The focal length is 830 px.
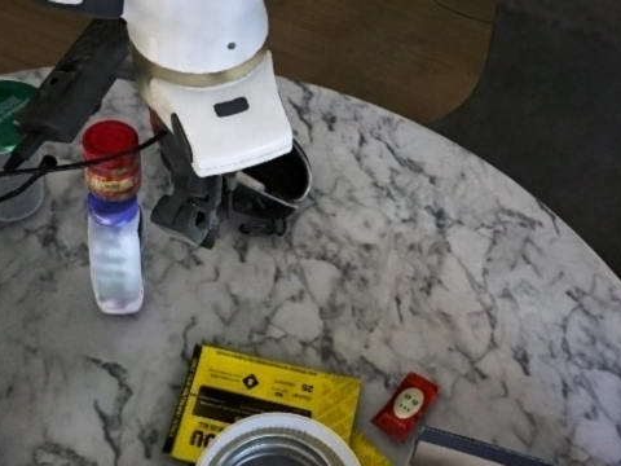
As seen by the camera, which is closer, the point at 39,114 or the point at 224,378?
the point at 39,114

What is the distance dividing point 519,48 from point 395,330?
81.0 cm

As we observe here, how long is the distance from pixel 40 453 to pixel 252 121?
361mm

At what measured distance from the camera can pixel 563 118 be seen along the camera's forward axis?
4.756ft

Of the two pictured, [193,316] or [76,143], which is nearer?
[193,316]

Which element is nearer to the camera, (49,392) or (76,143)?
(49,392)

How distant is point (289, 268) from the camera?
838 millimetres

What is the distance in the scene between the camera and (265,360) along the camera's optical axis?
739 mm

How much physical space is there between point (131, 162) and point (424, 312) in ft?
1.09

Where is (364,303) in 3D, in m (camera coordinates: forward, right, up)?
(0.823, 0.054, -0.070)

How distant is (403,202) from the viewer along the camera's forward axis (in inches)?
36.04

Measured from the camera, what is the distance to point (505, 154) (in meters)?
1.45

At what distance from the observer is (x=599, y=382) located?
0.80 m

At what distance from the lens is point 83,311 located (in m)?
0.78

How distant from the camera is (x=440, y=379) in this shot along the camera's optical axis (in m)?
0.78

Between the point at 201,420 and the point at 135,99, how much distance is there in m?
0.42

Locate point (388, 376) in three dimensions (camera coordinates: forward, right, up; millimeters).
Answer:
(774, 73, -134)
